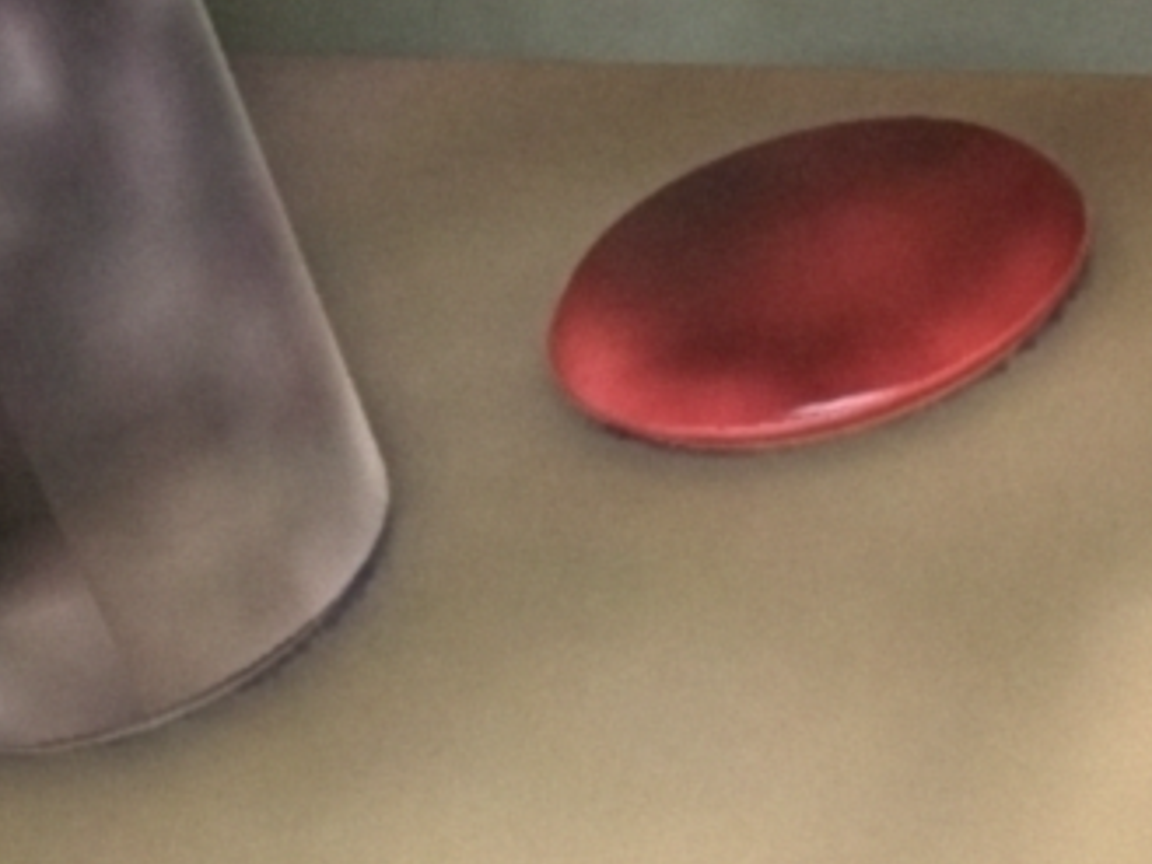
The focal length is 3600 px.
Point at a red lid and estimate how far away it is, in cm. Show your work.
Pixel: (891, 278)
Edge pixels: (553, 371), (1081, 195)
Apparent size = √((1081 - 553)² + (371 - 195)²) = 557 px
Real size ≈ 7.5 cm
Depth = focal length × real size / apparent size = 3600 × 7.5 / 557 = 48.5 cm
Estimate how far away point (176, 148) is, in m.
0.424
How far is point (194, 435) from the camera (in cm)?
43.4
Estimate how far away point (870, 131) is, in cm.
50.9
